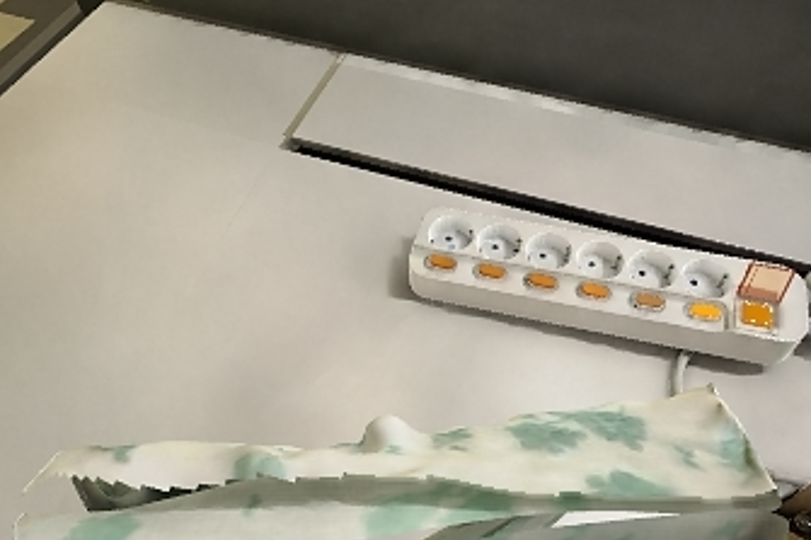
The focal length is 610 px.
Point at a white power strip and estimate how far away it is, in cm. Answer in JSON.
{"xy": [553, 291], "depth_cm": 49.1}
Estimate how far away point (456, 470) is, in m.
0.102
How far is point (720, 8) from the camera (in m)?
0.560
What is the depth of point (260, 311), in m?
0.530
